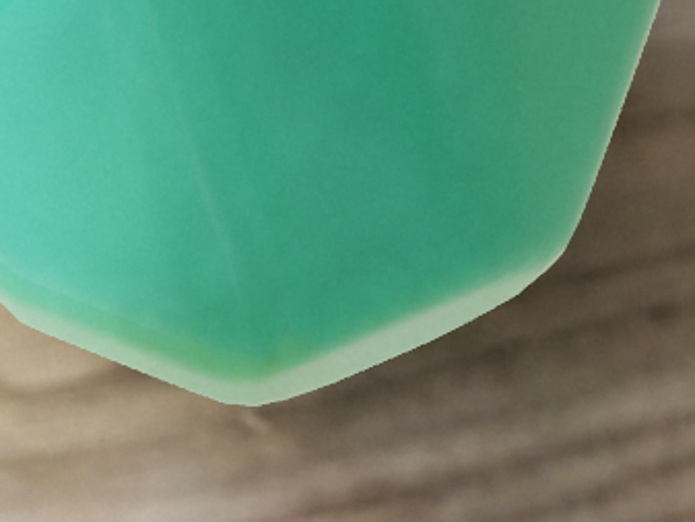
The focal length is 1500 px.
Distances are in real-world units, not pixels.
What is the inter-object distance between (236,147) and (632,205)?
86mm

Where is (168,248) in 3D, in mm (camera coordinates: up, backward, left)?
(1, -113, 14)

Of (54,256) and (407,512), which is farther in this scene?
(407,512)

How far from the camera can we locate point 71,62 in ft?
0.342

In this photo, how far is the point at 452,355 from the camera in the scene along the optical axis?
0.579 feet

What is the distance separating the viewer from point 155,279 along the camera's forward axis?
0.379 feet

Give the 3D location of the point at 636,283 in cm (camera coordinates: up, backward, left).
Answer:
(-0.3, -18.0, -3.4)

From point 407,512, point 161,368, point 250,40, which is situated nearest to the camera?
point 250,40

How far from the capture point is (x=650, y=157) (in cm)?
18.3

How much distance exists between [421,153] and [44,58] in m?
0.029

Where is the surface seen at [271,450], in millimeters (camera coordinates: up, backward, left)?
(-22, -173, 9)

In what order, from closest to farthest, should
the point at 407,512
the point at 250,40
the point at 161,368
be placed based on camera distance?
the point at 250,40
the point at 161,368
the point at 407,512

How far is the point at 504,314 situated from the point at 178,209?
0.075 metres

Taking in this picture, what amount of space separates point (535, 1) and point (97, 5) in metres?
0.035

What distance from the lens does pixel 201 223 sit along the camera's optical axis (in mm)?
111

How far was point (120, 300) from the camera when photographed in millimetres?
118

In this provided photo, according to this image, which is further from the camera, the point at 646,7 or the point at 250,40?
the point at 646,7

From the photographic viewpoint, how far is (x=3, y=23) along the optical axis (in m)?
0.104

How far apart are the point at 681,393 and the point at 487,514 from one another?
27mm

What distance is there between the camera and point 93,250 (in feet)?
0.378

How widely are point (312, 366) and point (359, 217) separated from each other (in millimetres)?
18

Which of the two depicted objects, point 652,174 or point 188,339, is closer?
point 188,339

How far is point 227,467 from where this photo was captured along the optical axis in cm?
17.2
